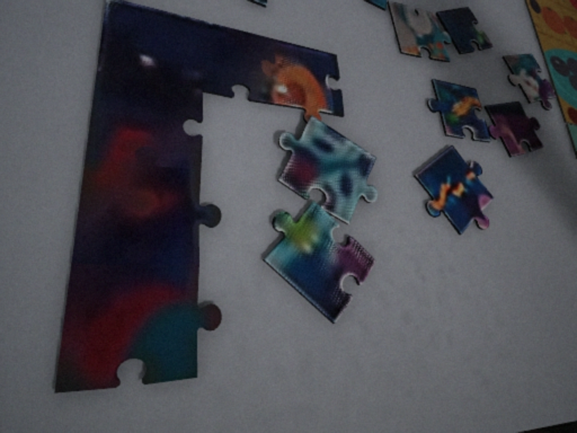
How far into the scene is the spot at [245, 246], counting from the camera?
16.5 cm
Depth to the spot at [6, 425], please.
11.6 cm
how far is the spot at [7, 29] from the spot at [399, 377] in real life
24.6 cm
Give the depth of the spot at [7, 29] relative to the camera.
15.6 cm
Range to the spot at [399, 377]?
17.3 cm
How far is the spot at [245, 246] from the spot at [278, 211]?
2.6 cm
For this image, determine the depth of the spot at [298, 314].
16.4 cm
Quick check: how far is the spot at [298, 314] from the spot at [132, 166]?
10.2 cm
